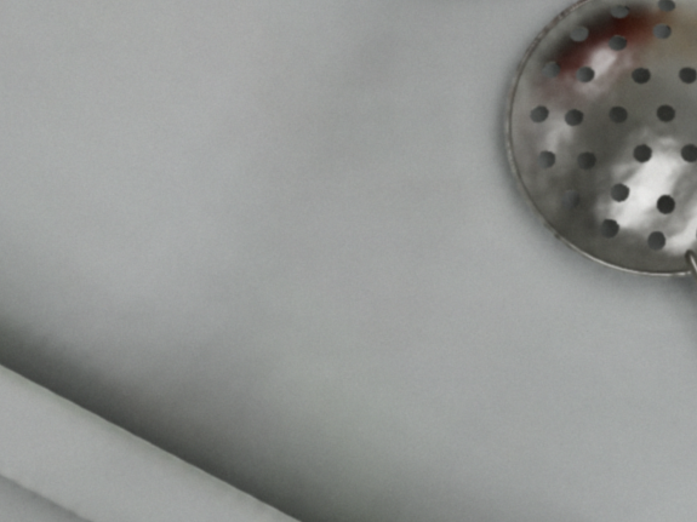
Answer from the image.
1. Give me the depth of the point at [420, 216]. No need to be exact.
That's 20 centimetres.
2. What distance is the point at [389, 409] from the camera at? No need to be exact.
The depth is 20 centimetres.
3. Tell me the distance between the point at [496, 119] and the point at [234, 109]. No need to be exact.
~4 centimetres
